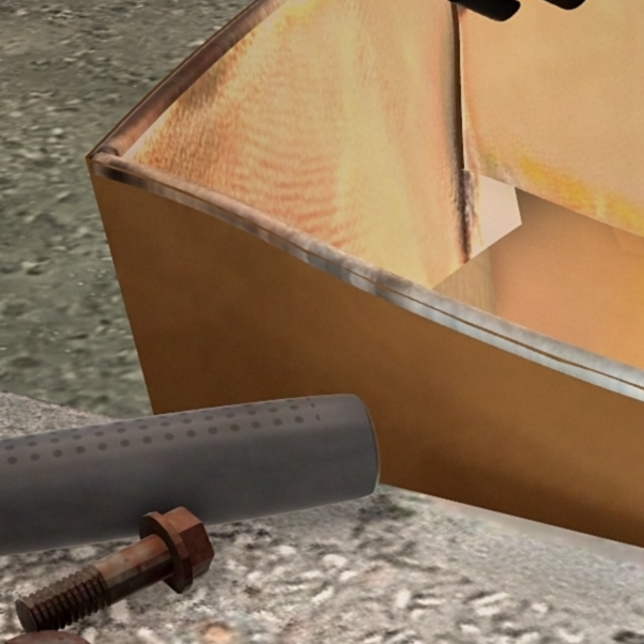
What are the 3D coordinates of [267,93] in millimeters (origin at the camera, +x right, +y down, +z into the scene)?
(-17, -74, 630)

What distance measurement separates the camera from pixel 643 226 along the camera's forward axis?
0.763 metres

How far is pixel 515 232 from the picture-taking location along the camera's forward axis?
812mm

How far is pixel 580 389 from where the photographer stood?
43.3 centimetres

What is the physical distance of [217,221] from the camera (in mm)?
496

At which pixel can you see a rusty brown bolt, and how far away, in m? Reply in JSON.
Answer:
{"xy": [57, 606], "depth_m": 0.412}

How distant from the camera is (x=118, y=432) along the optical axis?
0.438 metres

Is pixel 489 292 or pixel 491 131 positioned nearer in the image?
pixel 491 131

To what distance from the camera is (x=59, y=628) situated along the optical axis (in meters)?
0.416

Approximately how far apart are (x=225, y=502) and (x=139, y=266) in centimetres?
12.1

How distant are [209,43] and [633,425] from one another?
23.0 centimetres

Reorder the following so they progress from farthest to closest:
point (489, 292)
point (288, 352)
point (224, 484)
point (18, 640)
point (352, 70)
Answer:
point (489, 292) → point (352, 70) → point (288, 352) → point (224, 484) → point (18, 640)

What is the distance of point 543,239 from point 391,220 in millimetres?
132

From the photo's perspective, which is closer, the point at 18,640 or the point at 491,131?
the point at 18,640

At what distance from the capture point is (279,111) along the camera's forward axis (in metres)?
0.636

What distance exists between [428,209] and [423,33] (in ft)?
0.218

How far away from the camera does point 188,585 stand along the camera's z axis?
0.425 metres

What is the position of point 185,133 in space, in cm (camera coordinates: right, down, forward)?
(-4.1, -5.6, 58.1)
